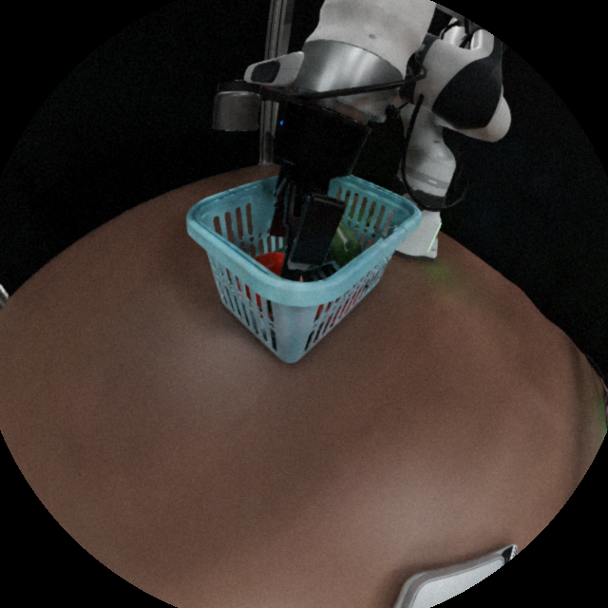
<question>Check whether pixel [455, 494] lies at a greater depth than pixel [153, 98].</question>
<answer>No</answer>
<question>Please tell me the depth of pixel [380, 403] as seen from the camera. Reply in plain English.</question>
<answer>Pixel [380, 403] is at a depth of 0.250 metres.</answer>
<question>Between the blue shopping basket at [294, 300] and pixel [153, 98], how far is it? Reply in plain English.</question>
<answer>The real-world distance between pixel [153, 98] and the blue shopping basket at [294, 300] is approximately 0.758 metres.</answer>
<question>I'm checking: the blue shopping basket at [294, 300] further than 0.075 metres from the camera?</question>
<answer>Yes</answer>
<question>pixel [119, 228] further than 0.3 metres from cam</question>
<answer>Yes</answer>
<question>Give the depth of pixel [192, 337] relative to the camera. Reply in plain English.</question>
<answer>Pixel [192, 337] sits 0.283 metres from the camera.</answer>
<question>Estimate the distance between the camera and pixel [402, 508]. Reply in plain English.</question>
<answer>The depth at pixel [402, 508] is 0.162 metres.</answer>
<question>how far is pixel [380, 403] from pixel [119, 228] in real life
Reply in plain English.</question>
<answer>Pixel [119, 228] and pixel [380, 403] sit about 0.719 metres from each other.</answer>
